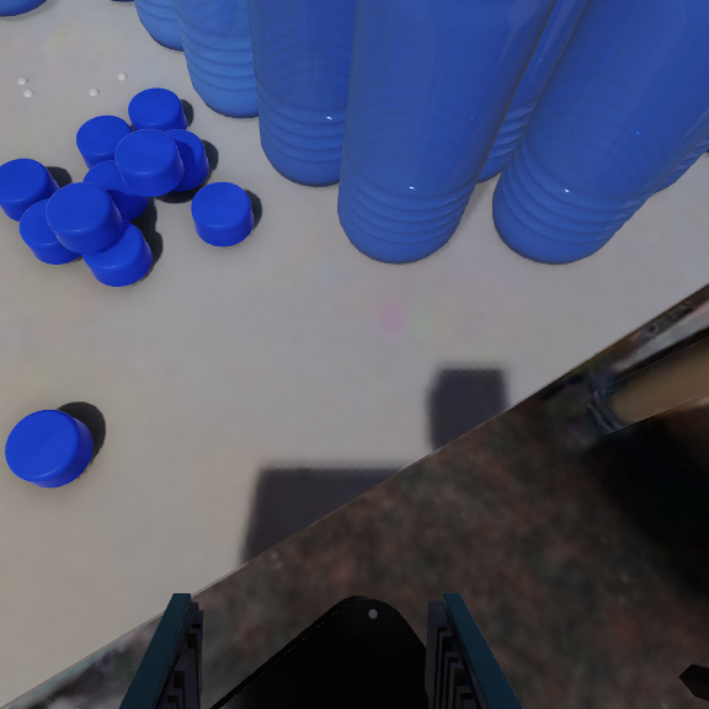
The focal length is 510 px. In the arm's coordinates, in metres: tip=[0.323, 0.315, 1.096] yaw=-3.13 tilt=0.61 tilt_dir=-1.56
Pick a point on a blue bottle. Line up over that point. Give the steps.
Blue bottle: pixel (430, 105)
Spot straight below the gripper: (304, 579)
Offset right in the image ≈ 0.036 m
Offset up in the image ≈ 0.146 m
Image right, in the arm's axes = (cos(yaw), sin(yaw)) = (cos(-3.13), sin(-3.13)) = (-1.000, -0.012)
Image up, in the arm's axes = (-sin(yaw), cos(yaw)) = (0.012, -1.000)
Move = offset right × image right + offset up × image up = 0.036 × (-1.000, -0.012) + 0.146 × (0.012, -1.000) = (-0.034, -0.146) m
Target = tip + move = (0.323, 0.315) + (-0.034, -0.146) = (0.289, 0.169) m
Distance to move = √((-0.034)² + (-0.146)²) = 0.150 m
Lined up already (within 0.02 m)? 0.150 ≥ 0.02, so no
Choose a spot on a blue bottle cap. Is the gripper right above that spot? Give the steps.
Blue bottle cap: pixel (53, 456)
Spot straight below the gripper: (304, 579)
Offset right in the image ≈ -0.097 m
Offset up in the image ≈ 0.055 m
Image right, in the arm's axes = (cos(yaw), sin(yaw)) = (cos(-3.13), sin(-3.13)) = (-1.000, -0.012)
Image up, in the arm's axes = (-sin(yaw), cos(yaw)) = (0.012, -1.000)
Move = offset right × image right + offset up × image up = -0.097 × (-1.000, -0.012) + 0.055 × (0.012, -1.000) = (0.098, -0.054) m
Target = tip + move = (0.323, 0.315) + (0.098, -0.054) = (0.421, 0.261) m
Distance to move = √(0.098² + (-0.054)²) = 0.112 m
Lined up (within 0.02 m)? 0.112 ≥ 0.02, so no
